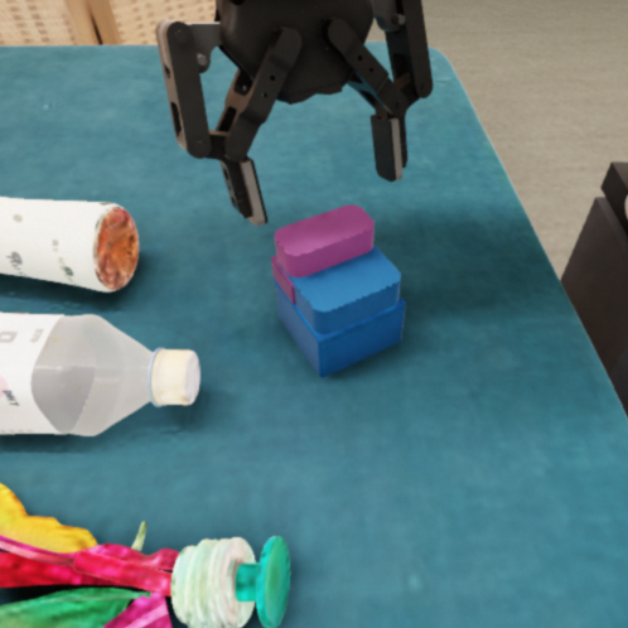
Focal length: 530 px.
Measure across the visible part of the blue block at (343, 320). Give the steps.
Real span ≈ 6.8 cm
Opposite edges: (334, 265), (351, 364)
Span in the image = √((351 − 334)² + (364 − 265)²) = 100 px
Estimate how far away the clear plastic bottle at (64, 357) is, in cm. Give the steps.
Real span ≈ 6.7 cm
Opposite edges: (63, 433), (65, 315)
Span in the image = √((65 − 63)² + (433 − 315)²) = 118 px
Distance = focal length × real span ÷ span in the image = 530 × 6.7 ÷ 118 = 30.1 cm
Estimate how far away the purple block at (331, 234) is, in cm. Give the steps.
Real span ≈ 7.3 cm
Opposite edges: (273, 276), (364, 211)
Span in the image = √((364 − 273)² + (276 − 211)²) = 112 px
Distance = focal length × real span ÷ span in the image = 530 × 7.3 ÷ 112 = 34.5 cm
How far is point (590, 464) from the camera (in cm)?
32.1
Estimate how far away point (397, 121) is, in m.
0.32
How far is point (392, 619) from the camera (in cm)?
26.3
